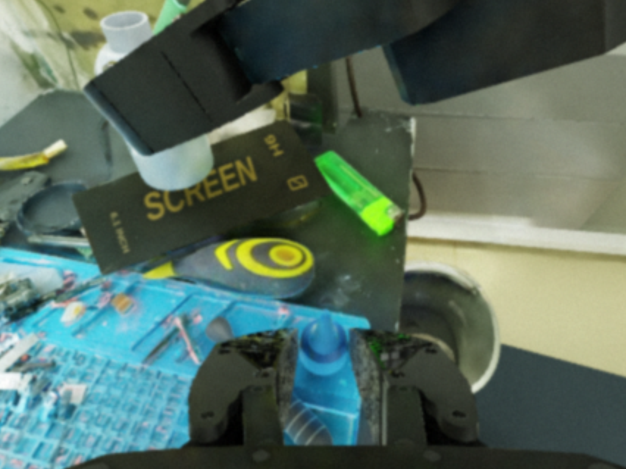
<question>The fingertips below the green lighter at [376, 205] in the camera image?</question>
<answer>yes</answer>
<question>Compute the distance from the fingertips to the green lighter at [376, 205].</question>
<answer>around 0.109 m</answer>
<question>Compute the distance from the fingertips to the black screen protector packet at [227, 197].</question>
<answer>around 0.109 m</answer>
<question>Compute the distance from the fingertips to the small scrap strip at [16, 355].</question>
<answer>around 0.160 m</answer>
